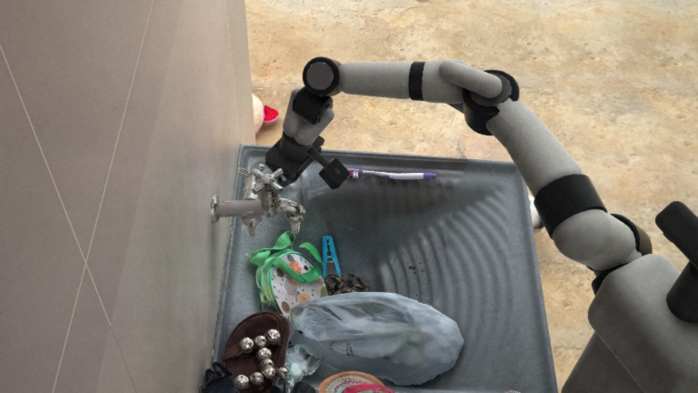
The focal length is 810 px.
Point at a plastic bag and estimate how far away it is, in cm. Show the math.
Pixel: (396, 324)
Opposite edges: (290, 314), (458, 353)
Size in pixels = √((458 - 290)² + (353 - 314)²) = 172 px
Actual size ≈ 30.8 cm
Depth = focal length × actual size / size in pixels = 810 × 30.8 / 172 = 145.0 cm
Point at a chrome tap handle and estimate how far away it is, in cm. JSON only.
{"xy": [267, 181], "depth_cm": 124.6}
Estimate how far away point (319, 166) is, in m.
1.646
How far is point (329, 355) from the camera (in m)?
1.452
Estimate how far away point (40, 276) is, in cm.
53.9
